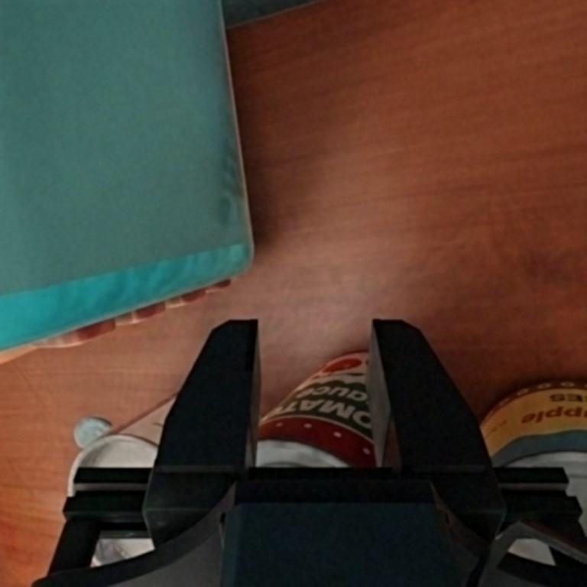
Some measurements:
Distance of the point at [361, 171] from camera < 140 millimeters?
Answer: no
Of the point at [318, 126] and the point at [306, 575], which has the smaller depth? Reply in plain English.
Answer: The point at [306, 575], it seems.
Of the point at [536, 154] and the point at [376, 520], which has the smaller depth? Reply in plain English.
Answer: The point at [376, 520] is closer to the camera.
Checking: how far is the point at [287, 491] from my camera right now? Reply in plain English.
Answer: 75 millimeters.
